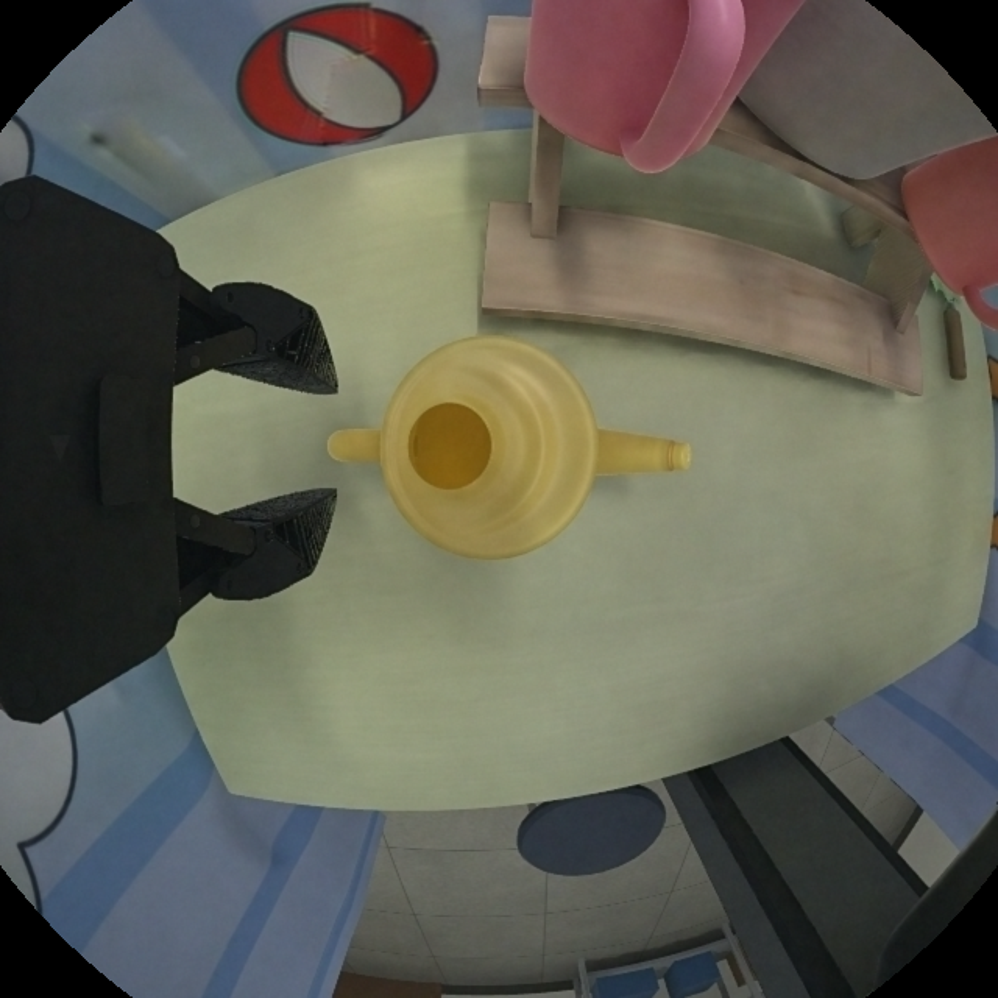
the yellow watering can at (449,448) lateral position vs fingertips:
right 3.9 cm
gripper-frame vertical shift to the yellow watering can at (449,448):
down 0.5 cm
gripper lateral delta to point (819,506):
right 35.5 cm
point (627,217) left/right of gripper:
right
